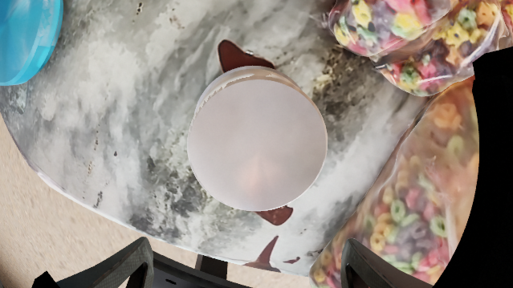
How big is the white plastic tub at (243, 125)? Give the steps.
True size ≈ 10.0 cm
Opposite edges: (235, 208), (281, 72)
Size in the image = √((281 - 235)² + (208 - 72)²) = 144 px
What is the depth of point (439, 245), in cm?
12.2
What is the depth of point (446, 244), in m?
0.113
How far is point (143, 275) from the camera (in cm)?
8.6
